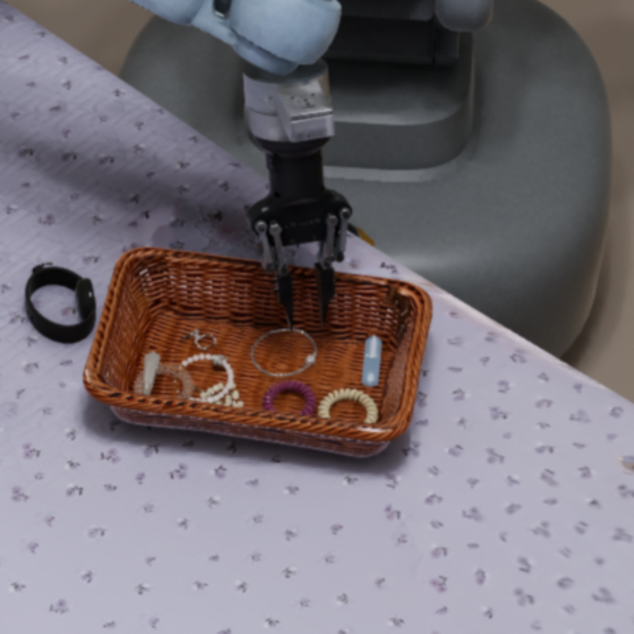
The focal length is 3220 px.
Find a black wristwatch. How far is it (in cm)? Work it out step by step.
Pixel: (57, 274)
Edges: (25, 289), (96, 320)
Span in the image = √((96 - 25)² + (320 - 289)²) = 77 px
Real span ≈ 7.2 cm
Distance = focal length × real span / span in the image = 3220 × 7.2 / 77 = 301.1 cm
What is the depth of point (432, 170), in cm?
345.5
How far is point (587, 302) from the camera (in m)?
3.558
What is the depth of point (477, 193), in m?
3.446
